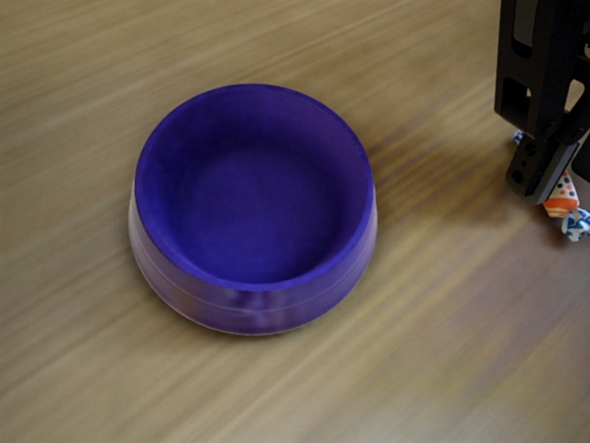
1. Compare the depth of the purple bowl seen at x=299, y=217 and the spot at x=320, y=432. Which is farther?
The purple bowl seen at x=299, y=217.
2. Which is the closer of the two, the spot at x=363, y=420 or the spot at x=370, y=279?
The spot at x=363, y=420.
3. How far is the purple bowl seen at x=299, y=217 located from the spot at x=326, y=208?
1.4 cm.
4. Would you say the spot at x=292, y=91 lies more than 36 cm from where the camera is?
No.
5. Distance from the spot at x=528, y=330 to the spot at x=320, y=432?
11.1 cm.
